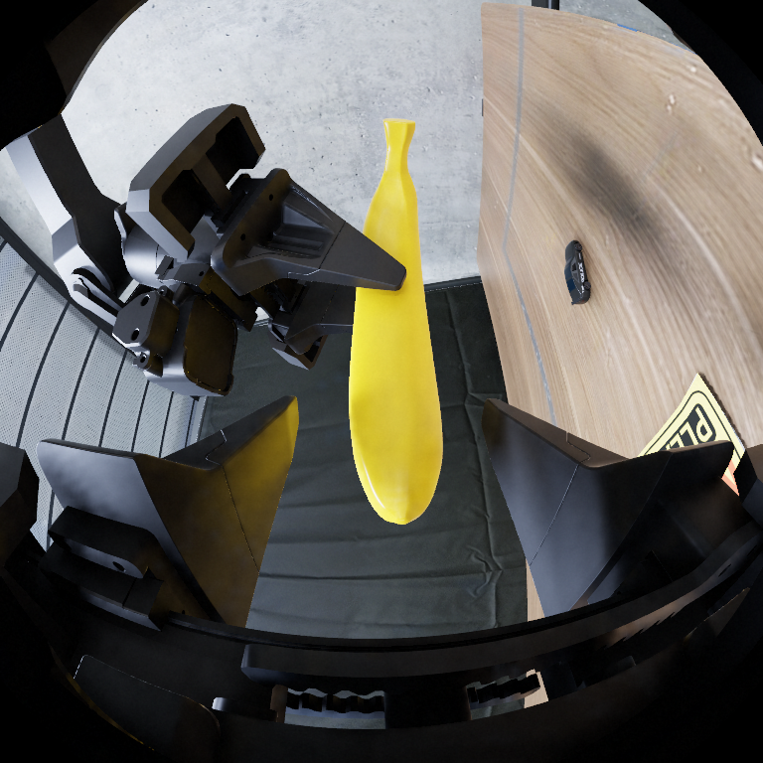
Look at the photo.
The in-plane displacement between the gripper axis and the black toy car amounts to 0.214 m right and 0.021 m up.
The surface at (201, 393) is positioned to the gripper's left.
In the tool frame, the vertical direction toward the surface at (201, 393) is down.
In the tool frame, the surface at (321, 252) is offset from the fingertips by 0.028 m left, 0.051 m up and 0.047 m forward.
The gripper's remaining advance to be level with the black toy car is 0.211 m.
